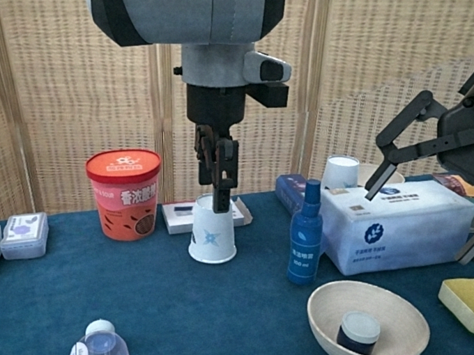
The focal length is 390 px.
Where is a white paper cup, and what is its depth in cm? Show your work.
Location: (217, 238)
Edge pixels: (192, 228), (233, 228)
Span in pixels = 233 − 192 = 41 px
Actual span ≈ 6.1 cm
Depth = focal length × actual span / span in pixels = 390 × 6.1 / 41 = 58.0 cm
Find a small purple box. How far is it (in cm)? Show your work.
Location: (21, 234)
Edge pixels: (2, 238), (47, 234)
Span in pixels = √((47 − 2)² + (238 − 234)²) = 45 px
Actual span ≈ 6.6 cm
Depth = focal length × actual span / span in pixels = 390 × 6.6 / 45 = 57.2 cm
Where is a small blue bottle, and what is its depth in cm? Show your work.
Location: (302, 223)
Edge pixels: (290, 241), (321, 244)
Span in pixels = √((321 − 290)² + (244 − 241)²) = 31 px
Actual span ≈ 3.9 cm
Depth = focal length × actual span / span in pixels = 390 × 3.9 / 31 = 49.1 cm
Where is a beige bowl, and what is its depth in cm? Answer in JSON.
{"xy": [403, 337], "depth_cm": 42.9}
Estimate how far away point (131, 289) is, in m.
0.53
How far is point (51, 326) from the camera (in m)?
0.47
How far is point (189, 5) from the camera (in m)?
0.33
